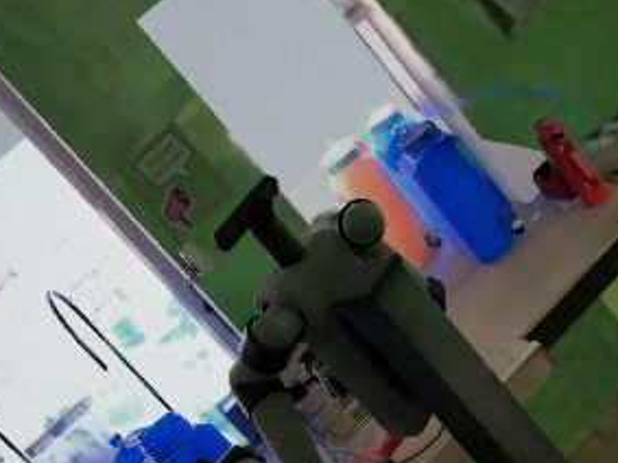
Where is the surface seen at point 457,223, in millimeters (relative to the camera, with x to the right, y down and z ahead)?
(397, -20, 2910)

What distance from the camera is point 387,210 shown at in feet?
10.564

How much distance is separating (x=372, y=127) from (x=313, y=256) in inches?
48.43

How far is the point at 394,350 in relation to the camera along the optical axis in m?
1.973

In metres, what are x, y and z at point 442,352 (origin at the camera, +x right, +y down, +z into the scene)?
(0.240, 0.219, 1.963)

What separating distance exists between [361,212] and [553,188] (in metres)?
1.108

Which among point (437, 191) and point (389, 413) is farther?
point (437, 191)

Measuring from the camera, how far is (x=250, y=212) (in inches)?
77.80

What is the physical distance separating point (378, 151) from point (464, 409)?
1.346 meters

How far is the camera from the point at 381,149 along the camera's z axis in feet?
10.486

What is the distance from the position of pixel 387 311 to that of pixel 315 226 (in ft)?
1.176

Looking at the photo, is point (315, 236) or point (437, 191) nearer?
point (315, 236)

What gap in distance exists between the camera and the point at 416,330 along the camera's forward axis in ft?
6.354

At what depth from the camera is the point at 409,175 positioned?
2.916m

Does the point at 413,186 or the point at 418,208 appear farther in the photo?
the point at 418,208

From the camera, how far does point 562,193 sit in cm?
295.7

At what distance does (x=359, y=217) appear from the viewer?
6.685 feet

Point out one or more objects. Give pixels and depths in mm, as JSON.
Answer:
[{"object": "red bottle", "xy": [555, 140], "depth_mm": 2748}, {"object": "blue jerrycan", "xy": [450, 197], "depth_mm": 2882}]
